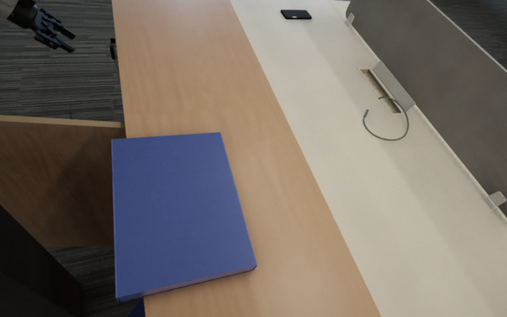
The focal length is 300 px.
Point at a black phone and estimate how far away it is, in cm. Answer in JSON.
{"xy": [297, 16], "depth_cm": 146.6}
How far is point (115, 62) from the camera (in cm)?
104.2
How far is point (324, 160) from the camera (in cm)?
96.7
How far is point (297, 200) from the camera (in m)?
0.68
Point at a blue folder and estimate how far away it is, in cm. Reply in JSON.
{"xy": [200, 235], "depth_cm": 54.6}
